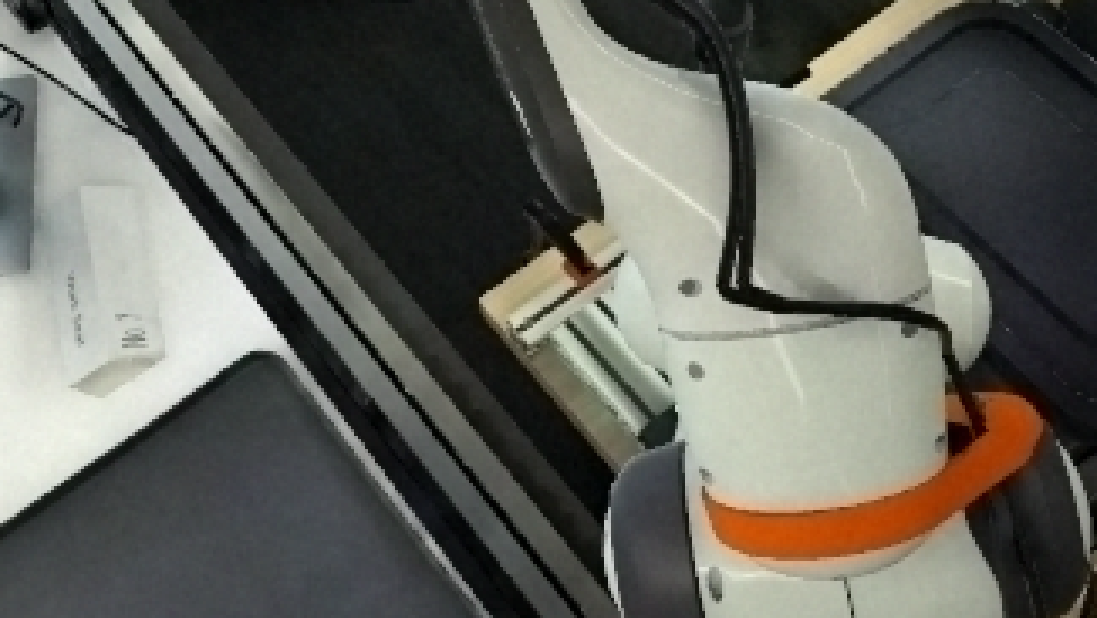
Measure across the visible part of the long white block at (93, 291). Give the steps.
Physical span ~ 10.0 cm
Edge pixels: (54, 298), (151, 282)
Span in pixels = sqrt((151 - 54)**2 + (298 - 282)**2) = 98 px
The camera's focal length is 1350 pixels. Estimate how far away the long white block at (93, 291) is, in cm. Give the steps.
Depth = focal length * physical span / span in pixels = 1350 * 10.0 / 98 = 137.8 cm
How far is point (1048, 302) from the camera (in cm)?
110.4
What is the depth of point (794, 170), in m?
0.500
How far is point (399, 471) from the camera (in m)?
1.587
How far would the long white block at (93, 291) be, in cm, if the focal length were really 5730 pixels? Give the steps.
Depth = focal length * physical span / span in pixels = 5730 * 10.0 / 98 = 584.7 cm
